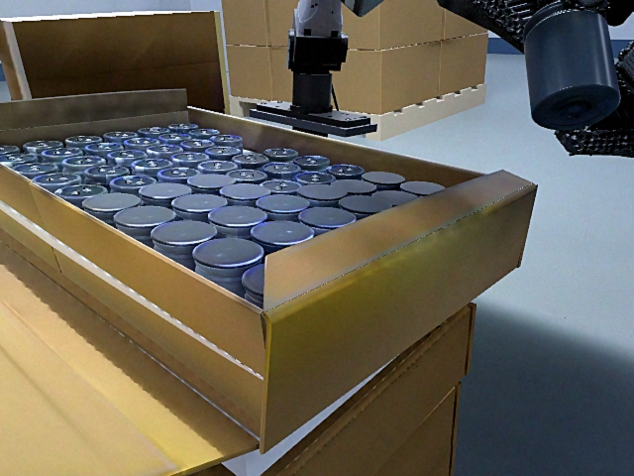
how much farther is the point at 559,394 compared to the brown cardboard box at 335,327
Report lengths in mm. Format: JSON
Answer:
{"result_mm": 562}
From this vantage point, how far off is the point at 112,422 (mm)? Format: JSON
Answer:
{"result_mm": 227}
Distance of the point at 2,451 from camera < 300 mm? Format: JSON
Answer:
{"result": true}
